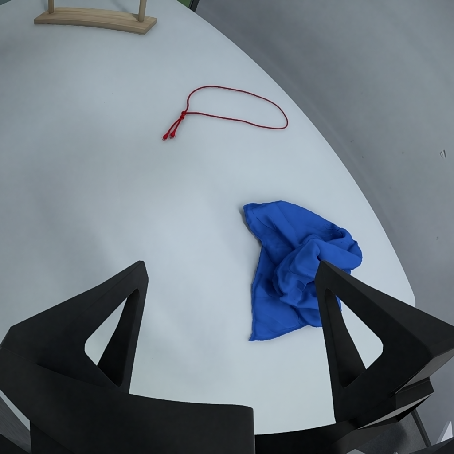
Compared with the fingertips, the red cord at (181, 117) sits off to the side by 0.077m left.
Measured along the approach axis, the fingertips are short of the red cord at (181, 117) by 0.291m.
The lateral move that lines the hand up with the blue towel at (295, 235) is 0.099m right.
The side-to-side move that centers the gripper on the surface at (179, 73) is 0.099m left.
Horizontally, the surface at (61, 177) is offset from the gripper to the left.
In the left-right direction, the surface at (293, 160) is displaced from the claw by 0.120m right.
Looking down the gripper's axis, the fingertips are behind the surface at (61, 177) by 0.166m.
